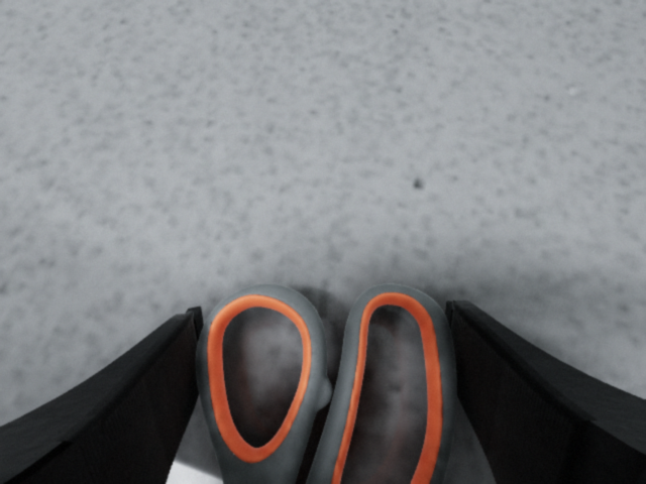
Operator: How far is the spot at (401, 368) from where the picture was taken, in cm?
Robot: 13.4 cm
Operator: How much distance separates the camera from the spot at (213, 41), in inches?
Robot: 7.2 in
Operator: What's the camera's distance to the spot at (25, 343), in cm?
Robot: 13.6 cm
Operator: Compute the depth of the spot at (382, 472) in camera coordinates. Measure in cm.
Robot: 12.3 cm
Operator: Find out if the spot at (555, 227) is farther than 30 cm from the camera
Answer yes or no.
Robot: no
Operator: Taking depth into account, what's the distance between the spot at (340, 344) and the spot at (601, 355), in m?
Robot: 0.090 m
